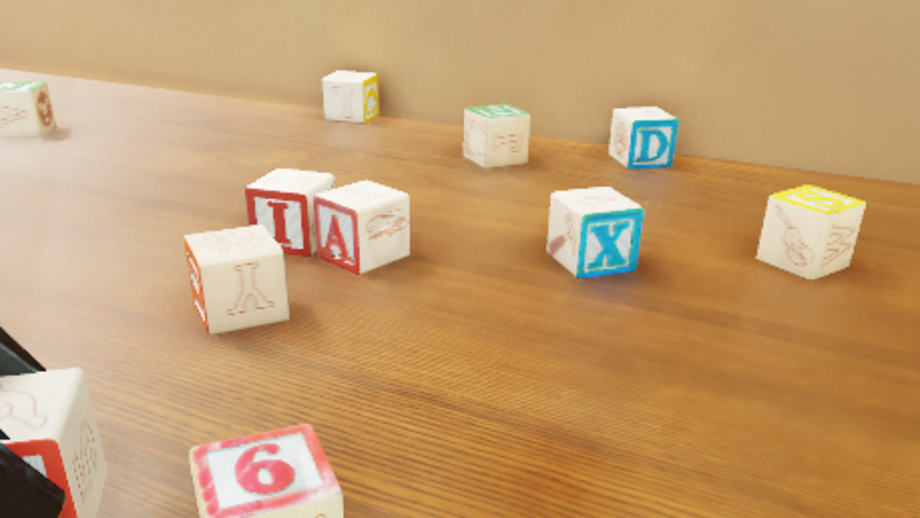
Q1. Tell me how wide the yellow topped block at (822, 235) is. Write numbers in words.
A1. Forty millimetres.

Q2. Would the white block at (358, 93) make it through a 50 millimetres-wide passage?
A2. Yes.

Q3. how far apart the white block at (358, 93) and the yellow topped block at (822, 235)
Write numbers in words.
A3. Three hundred forty-one millimetres.

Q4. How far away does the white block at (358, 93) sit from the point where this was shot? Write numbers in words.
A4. Five hundred sixty-five millimetres.

